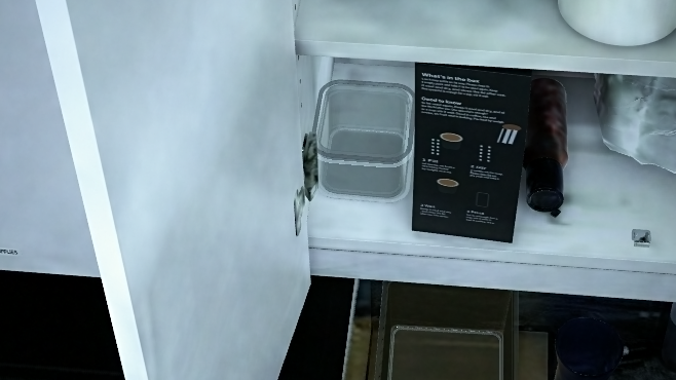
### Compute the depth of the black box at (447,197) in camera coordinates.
About 1.49m

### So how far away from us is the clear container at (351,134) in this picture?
About 1.65m

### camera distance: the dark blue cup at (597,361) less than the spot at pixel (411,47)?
Nope

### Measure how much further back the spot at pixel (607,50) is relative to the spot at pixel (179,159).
About 0.27m

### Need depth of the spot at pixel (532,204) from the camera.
About 1.55m

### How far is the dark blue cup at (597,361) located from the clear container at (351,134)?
About 0.59m

